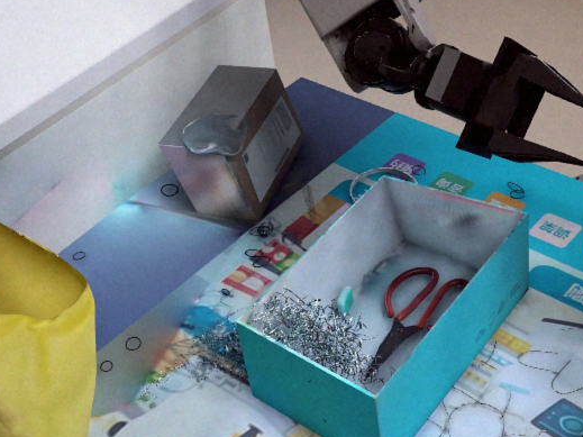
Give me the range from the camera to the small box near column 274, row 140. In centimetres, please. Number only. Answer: 110.3
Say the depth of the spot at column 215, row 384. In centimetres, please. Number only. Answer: 88.2
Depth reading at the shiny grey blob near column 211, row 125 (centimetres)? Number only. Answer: 102.3
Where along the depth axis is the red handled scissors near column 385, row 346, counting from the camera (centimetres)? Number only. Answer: 87.2
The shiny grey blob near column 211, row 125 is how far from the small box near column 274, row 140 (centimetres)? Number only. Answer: 10.9
